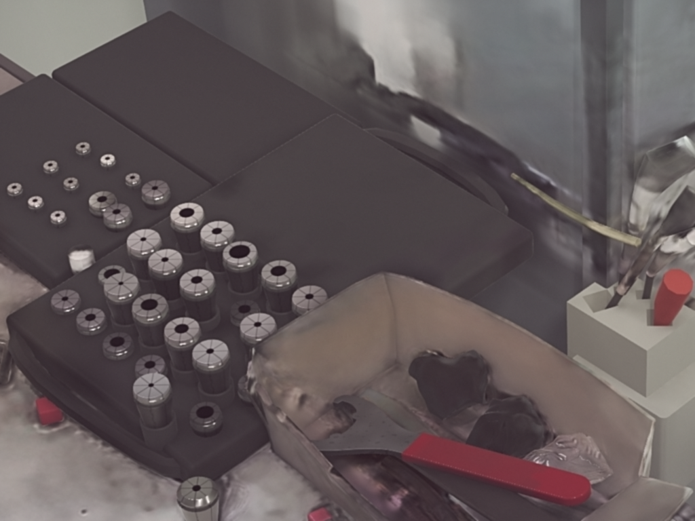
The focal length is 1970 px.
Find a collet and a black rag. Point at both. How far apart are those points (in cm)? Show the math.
Collet: at (275, 290), depth ≈ 159.8 cm
Black rag: at (460, 377), depth ≈ 152.4 cm
Difference across the image ≈ 16.0 cm
Depth difference = 159.8 − 152.4 = 7.4 cm
Total distance = √(difference across the image² + depth difference²) = √(16.0² + 7.4²) = 17.6 cm
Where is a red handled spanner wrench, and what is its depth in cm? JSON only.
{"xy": [551, 486], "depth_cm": 141.4}
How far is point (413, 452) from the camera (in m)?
1.483
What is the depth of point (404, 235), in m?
1.691
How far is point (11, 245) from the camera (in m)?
1.745
